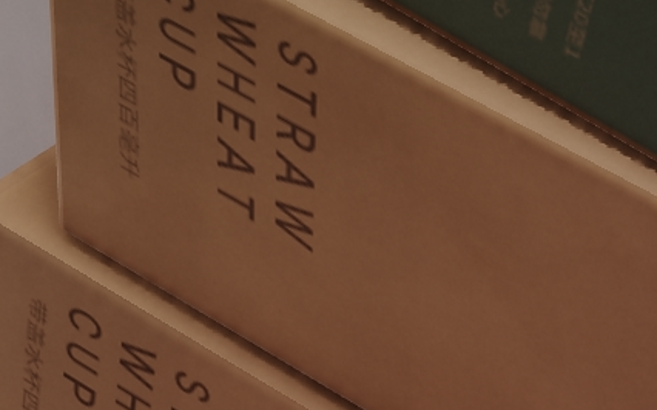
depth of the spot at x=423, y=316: 44cm
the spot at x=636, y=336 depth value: 41cm
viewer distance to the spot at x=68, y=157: 47cm
